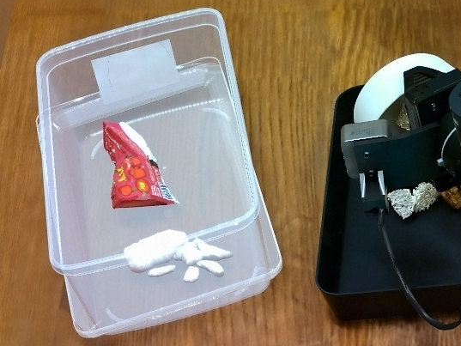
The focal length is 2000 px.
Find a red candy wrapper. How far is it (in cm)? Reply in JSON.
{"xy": [128, 174], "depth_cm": 187.5}
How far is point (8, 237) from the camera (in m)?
1.910
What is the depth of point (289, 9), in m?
2.079
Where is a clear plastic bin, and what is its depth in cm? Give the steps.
Position in the image: (143, 72)
Endpoints: (44, 193), (250, 152)
Span in pixels = √((250 - 44)² + (193 - 152)²) = 210 px
Actual span ≈ 18.8 cm
Depth = focal length × actual span / span in pixels = 2000 × 18.8 / 210 = 179.0 cm
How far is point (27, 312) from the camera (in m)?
1.827
